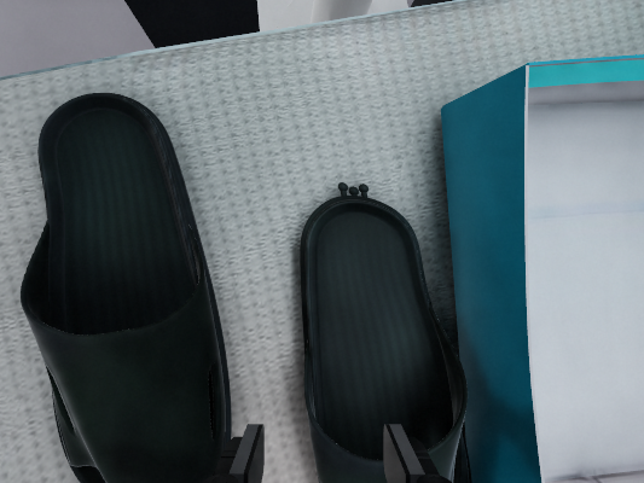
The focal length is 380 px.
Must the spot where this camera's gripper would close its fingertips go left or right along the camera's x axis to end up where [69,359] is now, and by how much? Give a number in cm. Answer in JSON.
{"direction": "left", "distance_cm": 13.8}

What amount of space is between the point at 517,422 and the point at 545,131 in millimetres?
222

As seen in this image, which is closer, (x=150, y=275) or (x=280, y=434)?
(x=150, y=275)

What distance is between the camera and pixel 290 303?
0.948ft

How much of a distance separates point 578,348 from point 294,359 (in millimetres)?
232

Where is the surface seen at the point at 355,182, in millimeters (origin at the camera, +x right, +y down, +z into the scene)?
(26, -45, 294)

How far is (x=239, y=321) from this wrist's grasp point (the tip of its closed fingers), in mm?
141

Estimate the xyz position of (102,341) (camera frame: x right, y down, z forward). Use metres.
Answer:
(-0.117, 0.053, 0.199)

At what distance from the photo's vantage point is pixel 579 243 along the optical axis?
313 millimetres

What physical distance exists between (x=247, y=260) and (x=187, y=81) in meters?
0.139

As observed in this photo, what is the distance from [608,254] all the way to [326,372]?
9.85 inches

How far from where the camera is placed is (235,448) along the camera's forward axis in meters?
0.149

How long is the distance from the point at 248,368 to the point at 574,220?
286mm

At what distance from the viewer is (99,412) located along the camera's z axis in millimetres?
211

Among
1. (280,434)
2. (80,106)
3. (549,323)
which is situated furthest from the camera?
(549,323)

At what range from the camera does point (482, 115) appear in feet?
0.798

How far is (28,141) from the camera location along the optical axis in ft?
0.871

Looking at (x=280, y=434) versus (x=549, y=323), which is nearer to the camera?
(x=280, y=434)

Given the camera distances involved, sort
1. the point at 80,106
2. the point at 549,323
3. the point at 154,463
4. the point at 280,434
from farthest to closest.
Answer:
the point at 549,323
the point at 280,434
the point at 80,106
the point at 154,463

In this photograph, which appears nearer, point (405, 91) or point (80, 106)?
point (80, 106)

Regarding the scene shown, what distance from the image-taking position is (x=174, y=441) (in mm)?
224

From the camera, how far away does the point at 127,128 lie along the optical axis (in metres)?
0.255

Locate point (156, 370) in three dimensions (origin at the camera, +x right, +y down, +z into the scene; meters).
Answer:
(-0.094, 0.073, 0.212)

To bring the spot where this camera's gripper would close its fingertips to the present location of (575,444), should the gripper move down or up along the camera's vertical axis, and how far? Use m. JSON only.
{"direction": "down", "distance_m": 0.078}

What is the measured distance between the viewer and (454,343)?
30.5 centimetres

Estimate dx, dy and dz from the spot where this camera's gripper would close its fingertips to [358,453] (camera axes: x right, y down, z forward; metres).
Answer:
(0.026, 0.067, 0.118)

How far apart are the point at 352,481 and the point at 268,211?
18.6 centimetres
